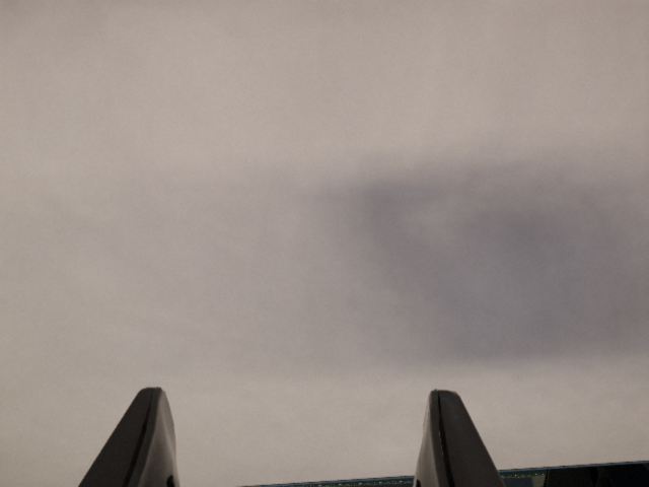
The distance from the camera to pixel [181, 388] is 22.3 centimeters.
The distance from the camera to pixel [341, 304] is 19.5 centimeters.
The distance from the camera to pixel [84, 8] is 13.3 centimeters.
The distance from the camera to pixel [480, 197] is 16.8 centimeters.
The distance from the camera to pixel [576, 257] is 18.3 centimeters.
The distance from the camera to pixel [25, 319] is 19.8 centimeters.
